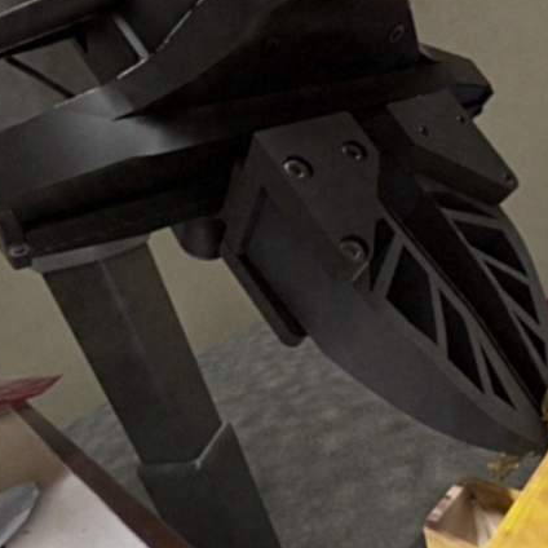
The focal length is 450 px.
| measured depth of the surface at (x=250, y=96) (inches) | 4 |
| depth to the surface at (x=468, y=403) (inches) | 3 |
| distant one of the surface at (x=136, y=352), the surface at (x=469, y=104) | surface at (x=136, y=352) |
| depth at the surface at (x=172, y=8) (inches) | 4 |
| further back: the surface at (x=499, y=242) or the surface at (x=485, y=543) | surface at (x=499, y=242) |
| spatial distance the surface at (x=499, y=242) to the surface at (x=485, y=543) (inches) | 3 |
